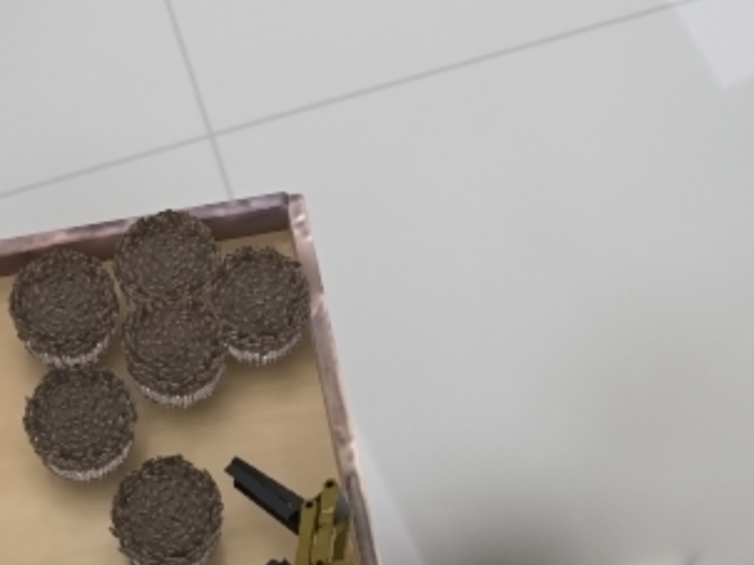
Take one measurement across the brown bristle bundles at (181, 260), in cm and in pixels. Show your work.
Physical size ~ 7.2 cm
Endpoints: (115, 260), (220, 260)
Apparent size = 220 - 115 = 105 px
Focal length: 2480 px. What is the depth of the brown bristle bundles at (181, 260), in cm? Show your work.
Distance = focal length * physical size / apparent size = 2480 * 7.2 / 105 = 170.1 cm
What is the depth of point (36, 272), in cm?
167.4
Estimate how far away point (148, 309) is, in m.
1.658
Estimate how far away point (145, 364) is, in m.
1.642
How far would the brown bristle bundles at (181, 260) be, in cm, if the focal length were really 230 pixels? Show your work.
Distance = focal length * physical size / apparent size = 230 * 7.2 / 105 = 15.8 cm
